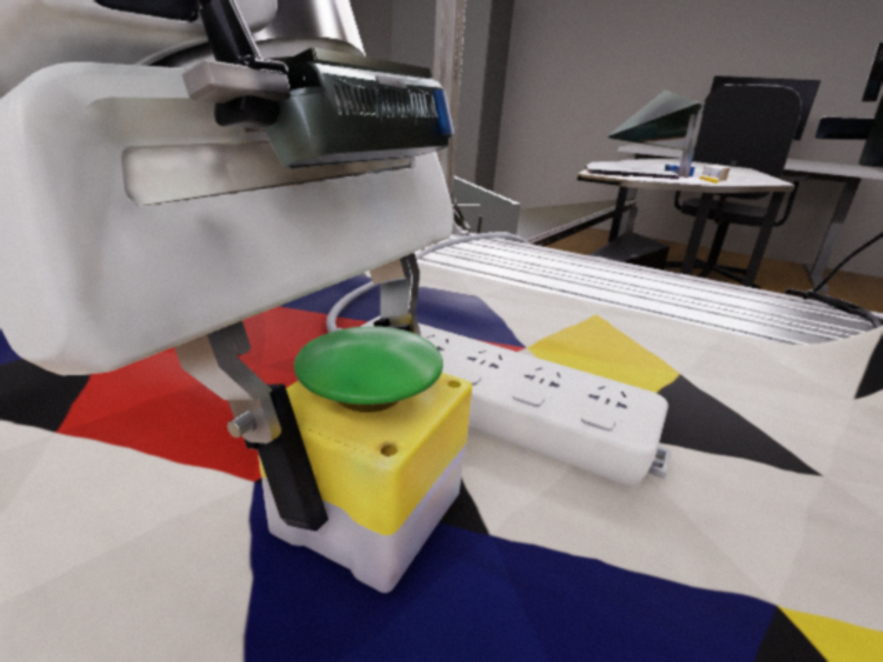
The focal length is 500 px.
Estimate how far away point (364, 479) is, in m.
0.183
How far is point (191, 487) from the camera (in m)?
0.257
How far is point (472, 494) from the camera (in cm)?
26.6
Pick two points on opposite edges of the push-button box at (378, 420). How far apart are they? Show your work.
Physical span ≈ 10.3 cm
Opposite edges: (330, 559), (409, 332)
Span in pixels = √((409 − 330)² + (559 − 332)²) = 240 px
